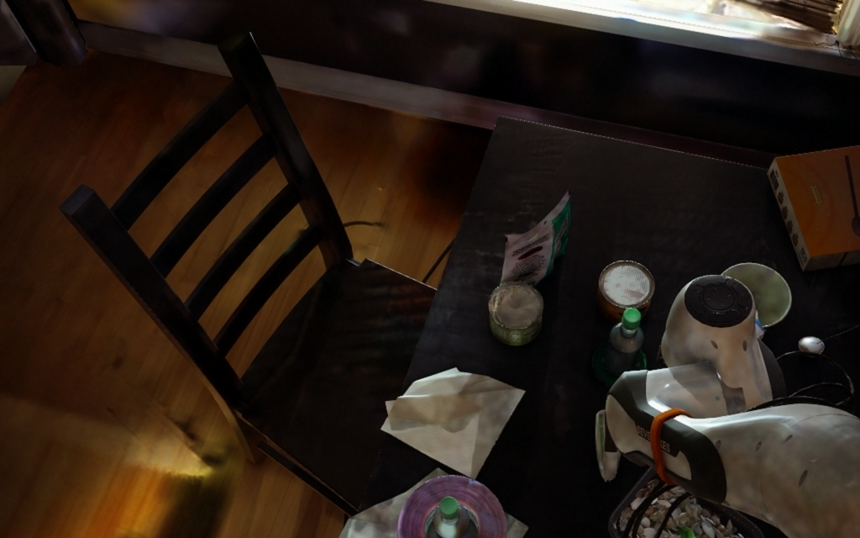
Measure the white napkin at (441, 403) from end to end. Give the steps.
Real span ~ 15.8 cm
Edges: (410, 385), (499, 436)
Apparent span = sqrt((499 - 410)**2 + (436 - 385)**2) = 103 px
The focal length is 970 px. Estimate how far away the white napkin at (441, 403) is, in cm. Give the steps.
Distance from the camera = focal length * real span / apparent span = 970 * 15.8 / 103 = 148.8 cm
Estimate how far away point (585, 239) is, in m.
1.64
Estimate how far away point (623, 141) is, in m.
1.74
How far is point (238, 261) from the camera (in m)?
1.73
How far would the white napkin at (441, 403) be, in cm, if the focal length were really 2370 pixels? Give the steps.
Distance from the camera = focal length * real span / apparent span = 2370 * 15.8 / 103 = 363.6 cm
